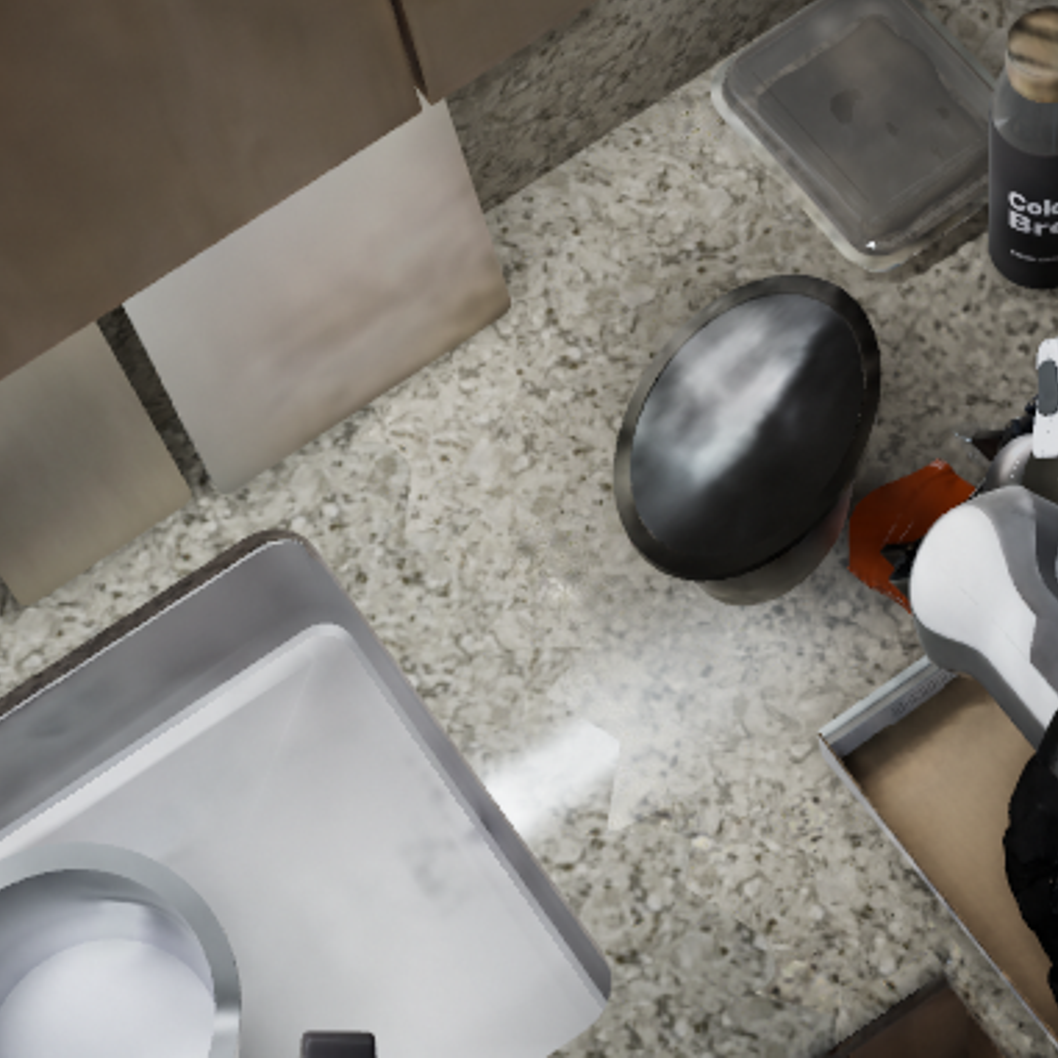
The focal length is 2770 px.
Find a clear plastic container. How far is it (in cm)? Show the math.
Position in the image: (856, 70)
Opposite edges: (791, 19), (960, 210)
Size in pixels = √((960 − 791)² + (210 − 19)²) = 255 px
True size ≈ 17.8 cm
Distance = focal length × true size ÷ size in pixels = 2770 × 17.8 ÷ 255 = 193.4 cm
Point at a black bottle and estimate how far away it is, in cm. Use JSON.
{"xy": [1042, 220], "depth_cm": 173.5}
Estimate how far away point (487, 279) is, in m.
1.838
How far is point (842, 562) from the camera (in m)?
1.754
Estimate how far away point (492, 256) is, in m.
1.826
